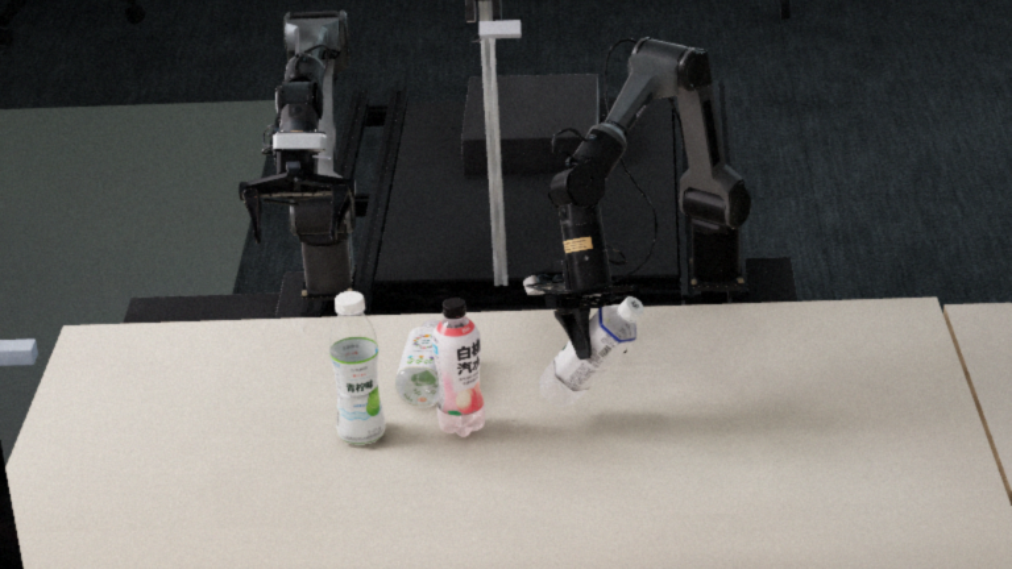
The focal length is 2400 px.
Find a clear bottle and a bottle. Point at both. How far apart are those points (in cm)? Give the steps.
Clear bottle: at (608, 343), depth ≈ 327.0 cm
Bottle: at (460, 376), depth ≈ 330.9 cm
Difference in the image plane ≈ 20.7 cm
Depth difference = 330.9 - 327.0 = 3.9 cm
Straight-line distance = sqrt(difference in the image plane^2 + depth difference^2) = sqrt(20.7^2 + 3.9^2) = 21.1 cm
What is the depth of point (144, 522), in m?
3.226
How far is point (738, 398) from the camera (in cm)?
342.6
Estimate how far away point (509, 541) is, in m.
3.145
